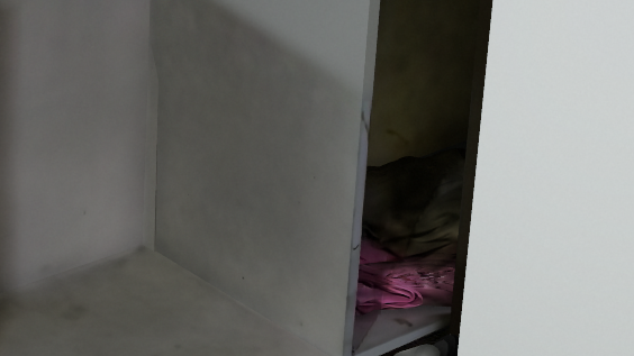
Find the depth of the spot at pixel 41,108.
Its depth is about 324 centimetres.
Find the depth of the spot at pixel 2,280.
Its depth is about 331 centimetres.
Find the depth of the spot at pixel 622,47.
Its depth is about 140 centimetres.
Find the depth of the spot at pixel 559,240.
Its depth is about 148 centimetres.
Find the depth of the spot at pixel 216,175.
Its depth is about 331 centimetres.
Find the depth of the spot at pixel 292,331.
Its depth is about 326 centimetres.
